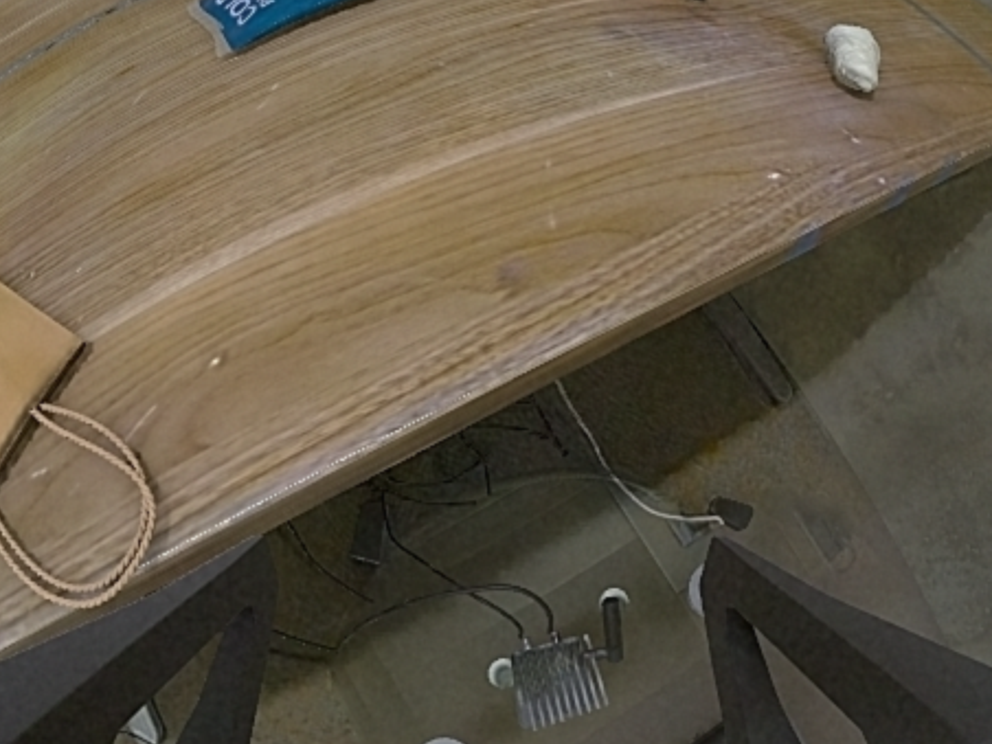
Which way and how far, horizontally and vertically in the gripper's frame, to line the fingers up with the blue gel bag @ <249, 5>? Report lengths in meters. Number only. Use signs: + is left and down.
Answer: (0.156, -0.175)
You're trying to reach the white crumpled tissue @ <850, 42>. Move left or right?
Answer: right
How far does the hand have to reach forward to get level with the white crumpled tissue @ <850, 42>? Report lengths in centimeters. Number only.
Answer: 27.5
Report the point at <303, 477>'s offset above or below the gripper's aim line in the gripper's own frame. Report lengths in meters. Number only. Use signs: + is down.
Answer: 0.033
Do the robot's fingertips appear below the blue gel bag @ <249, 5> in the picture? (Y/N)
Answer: Y.
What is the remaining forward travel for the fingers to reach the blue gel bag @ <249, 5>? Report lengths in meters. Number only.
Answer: 0.315
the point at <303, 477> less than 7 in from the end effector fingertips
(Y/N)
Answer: Y.
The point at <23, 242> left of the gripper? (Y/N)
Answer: Y.
